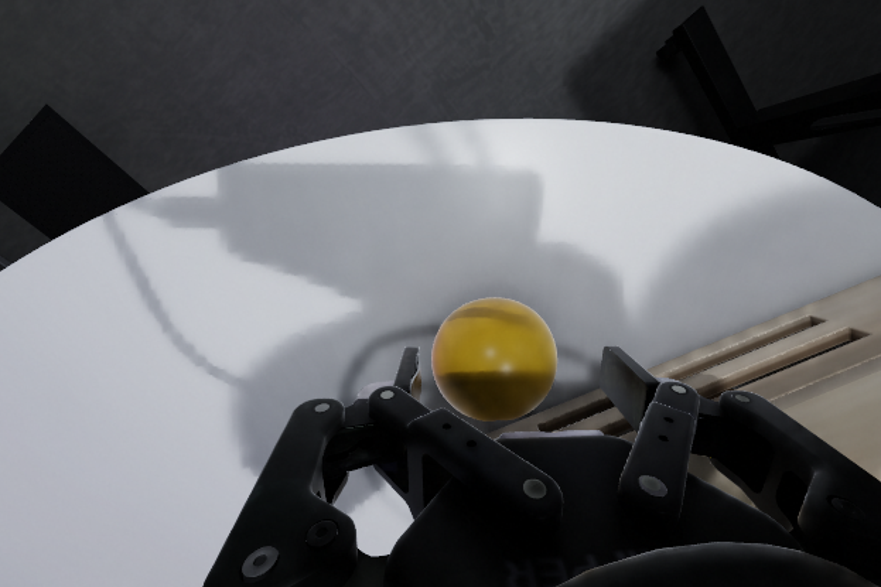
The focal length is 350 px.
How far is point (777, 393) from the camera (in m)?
0.16
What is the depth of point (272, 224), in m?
0.16
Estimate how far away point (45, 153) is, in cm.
76.2
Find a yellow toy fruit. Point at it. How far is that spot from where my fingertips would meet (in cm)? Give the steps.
Where the fingertips would meet: pixel (508, 353), depth: about 17.3 cm
Yellow toy fruit: pixel (495, 381), depth: about 14.2 cm
Ahead = object depth - fingertip depth = 14.2 - 17.3 = -3.1 cm
Right of the fingertips: about -0.8 cm
Down from the fingertips: about 0.7 cm
Total distance = sqrt(ahead^2 + right^2 + down^2) = sqrt((-3.1)^2 + (-0.8)^2 + 0.7^2) = 3.3 cm
